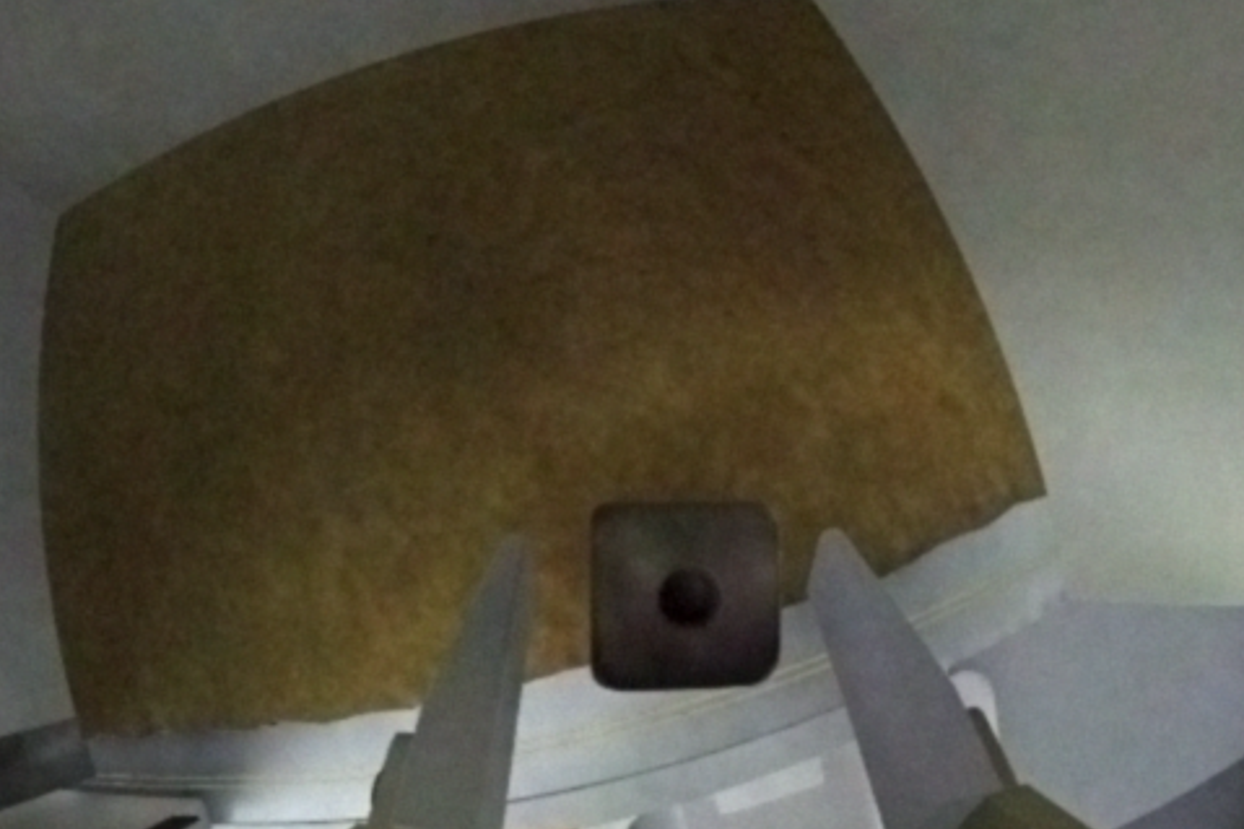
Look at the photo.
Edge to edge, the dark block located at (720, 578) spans 3.5 centimetres.
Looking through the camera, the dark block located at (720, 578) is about 10.3 centimetres away.
